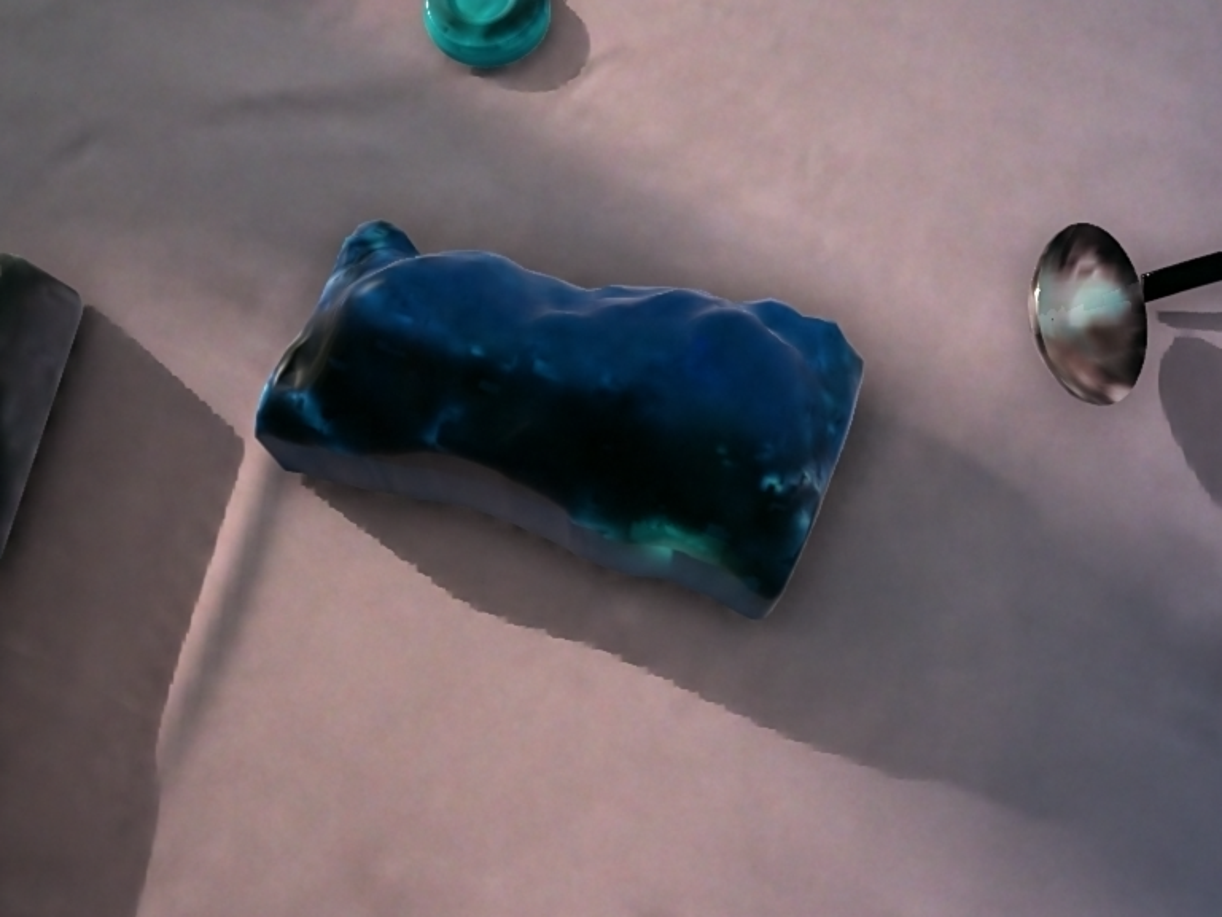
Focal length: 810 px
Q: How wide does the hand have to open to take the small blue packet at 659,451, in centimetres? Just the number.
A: 4.9
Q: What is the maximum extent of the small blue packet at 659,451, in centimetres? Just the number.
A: 10.1
